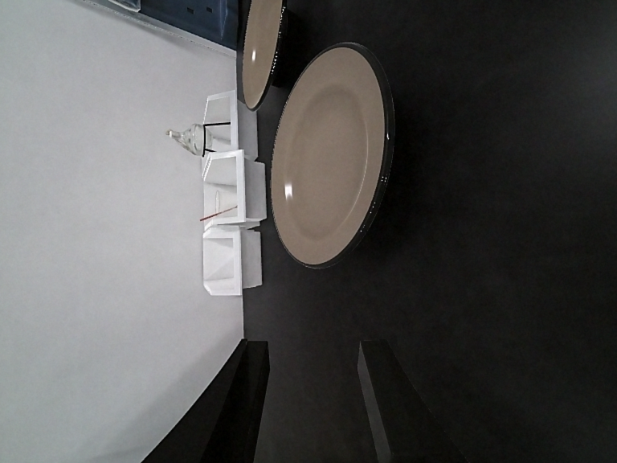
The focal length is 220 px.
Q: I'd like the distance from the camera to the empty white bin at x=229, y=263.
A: The empty white bin at x=229, y=263 sits about 70.8 cm away.
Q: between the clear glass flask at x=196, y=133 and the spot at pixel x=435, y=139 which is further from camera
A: the clear glass flask at x=196, y=133
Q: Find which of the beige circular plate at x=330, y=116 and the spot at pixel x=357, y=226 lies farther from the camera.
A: The beige circular plate at x=330, y=116, by depth.
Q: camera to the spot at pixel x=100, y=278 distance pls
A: Roughly 55.5 cm.
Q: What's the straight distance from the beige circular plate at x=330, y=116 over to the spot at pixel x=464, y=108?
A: 13.4 cm or so.
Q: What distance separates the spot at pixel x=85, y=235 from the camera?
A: I'd say 54.9 cm.
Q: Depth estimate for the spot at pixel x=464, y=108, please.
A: Estimated at 16.1 cm.
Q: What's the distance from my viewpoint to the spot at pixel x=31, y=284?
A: Maybe 49.6 cm.
